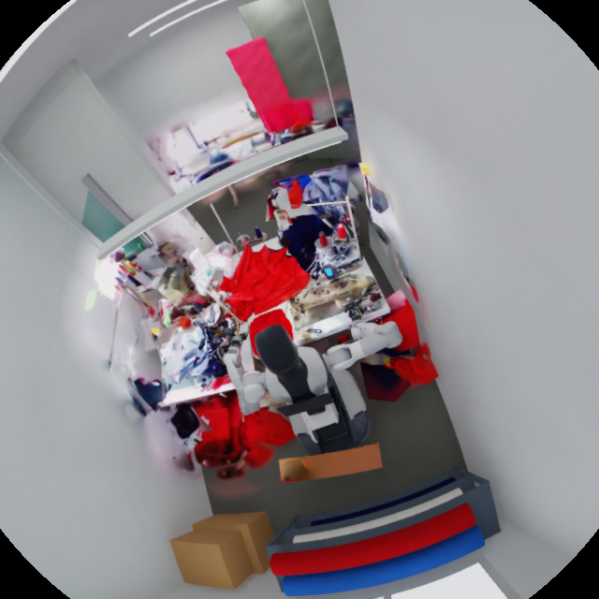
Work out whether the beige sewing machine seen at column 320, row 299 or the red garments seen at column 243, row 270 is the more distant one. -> red garments
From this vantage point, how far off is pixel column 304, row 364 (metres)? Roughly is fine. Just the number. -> 1.2
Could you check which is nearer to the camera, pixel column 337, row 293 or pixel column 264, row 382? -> pixel column 264, row 382
